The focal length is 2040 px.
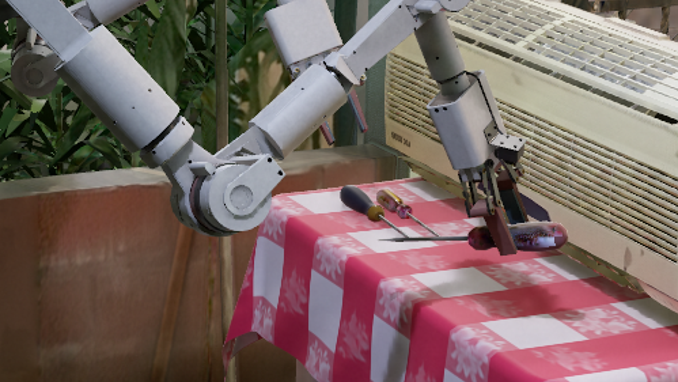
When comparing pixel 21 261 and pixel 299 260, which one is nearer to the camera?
pixel 299 260

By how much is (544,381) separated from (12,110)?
2.10 meters

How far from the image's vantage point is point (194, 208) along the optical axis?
6.644ft

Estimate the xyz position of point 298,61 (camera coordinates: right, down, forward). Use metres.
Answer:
(-0.056, -0.177, 2.806)

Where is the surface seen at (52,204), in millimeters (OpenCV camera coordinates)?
(-538, 26, 3839)

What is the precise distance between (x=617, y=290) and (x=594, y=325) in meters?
0.14

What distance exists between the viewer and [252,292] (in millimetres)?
2907

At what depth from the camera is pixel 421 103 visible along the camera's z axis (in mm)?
2836

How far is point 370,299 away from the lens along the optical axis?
2.57 m

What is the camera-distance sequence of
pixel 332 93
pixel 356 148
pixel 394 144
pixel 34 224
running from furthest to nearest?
pixel 356 148
pixel 34 224
pixel 394 144
pixel 332 93

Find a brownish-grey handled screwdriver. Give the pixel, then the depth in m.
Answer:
(538,230), 2.313 m

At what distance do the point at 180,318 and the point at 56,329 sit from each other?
250mm

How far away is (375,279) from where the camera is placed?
2557mm

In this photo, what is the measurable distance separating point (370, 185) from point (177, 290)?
110.4cm

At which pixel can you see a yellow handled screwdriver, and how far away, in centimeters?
[401,211], 279.5 centimeters

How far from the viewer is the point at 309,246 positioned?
2737mm

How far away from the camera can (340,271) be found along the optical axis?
2648 millimetres

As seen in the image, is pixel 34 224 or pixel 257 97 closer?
pixel 34 224

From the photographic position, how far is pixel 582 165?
8.050 feet
